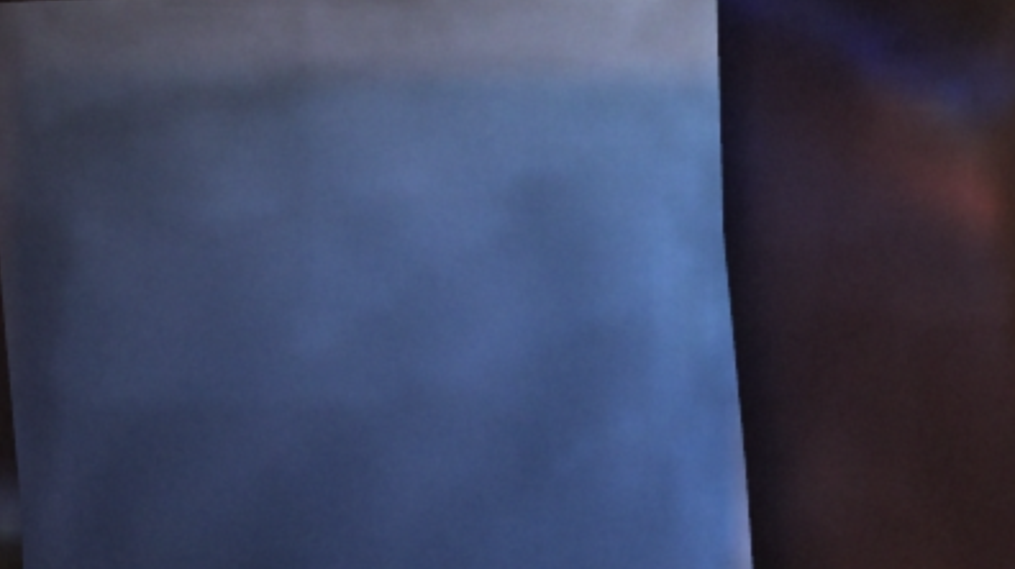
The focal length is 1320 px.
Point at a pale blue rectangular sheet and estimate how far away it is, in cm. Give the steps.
Location: (442, 447)
Opposite edges: (18, 459), (740, 418)
Size in the image = sqrt((740 - 18)^2 + (459 - 418)^2) = 723 px
Actual size ≈ 6.9 cm
Distance from the camera = focal length * actual size / size in the image = 1320 * 6.9 / 723 = 12.6 cm
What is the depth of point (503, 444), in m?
0.13
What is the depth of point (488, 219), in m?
0.13
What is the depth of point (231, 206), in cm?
12.6
